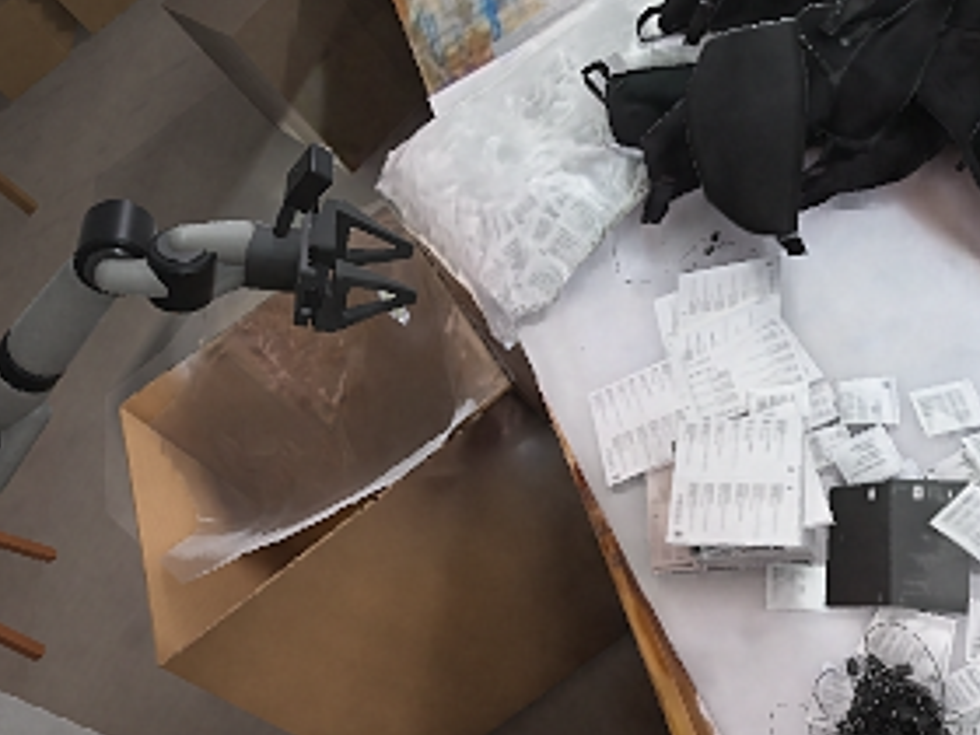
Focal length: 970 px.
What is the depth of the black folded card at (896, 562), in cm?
65.9
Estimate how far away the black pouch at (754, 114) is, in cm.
86.7
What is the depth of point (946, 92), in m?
0.781
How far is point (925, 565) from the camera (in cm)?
63.9
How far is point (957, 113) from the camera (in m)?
0.774
